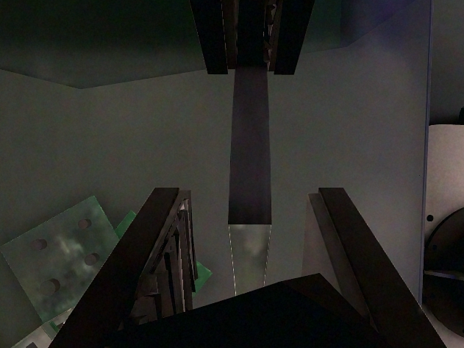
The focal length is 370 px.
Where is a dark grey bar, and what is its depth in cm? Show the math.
Pixel: (256, 193)
Opposite edges: (231, 134), (269, 134)
Span in the image = 269 - 231 = 38 px
True span ≈ 1.1 cm
Distance = focal length · true span / span in the image = 370 · 1.1 / 38 = 10.7 cm
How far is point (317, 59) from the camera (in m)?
0.214
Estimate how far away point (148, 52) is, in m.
0.210
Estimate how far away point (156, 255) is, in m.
0.069
